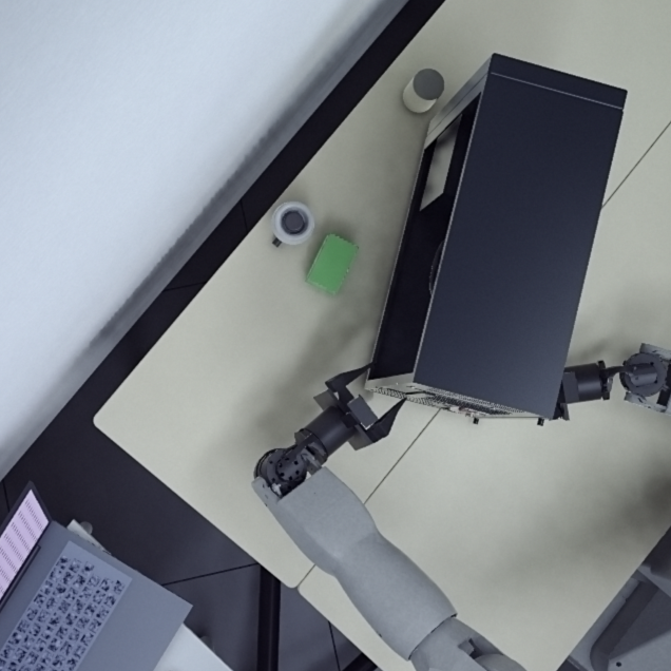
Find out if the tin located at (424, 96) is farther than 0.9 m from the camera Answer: yes
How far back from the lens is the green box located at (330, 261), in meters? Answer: 2.12
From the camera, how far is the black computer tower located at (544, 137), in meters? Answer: 1.78
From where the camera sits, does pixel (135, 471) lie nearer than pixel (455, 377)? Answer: no
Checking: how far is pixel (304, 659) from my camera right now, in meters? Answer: 2.91
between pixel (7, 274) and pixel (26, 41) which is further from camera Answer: pixel (7, 274)
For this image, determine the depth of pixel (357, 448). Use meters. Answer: 2.06
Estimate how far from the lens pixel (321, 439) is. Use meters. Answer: 1.99
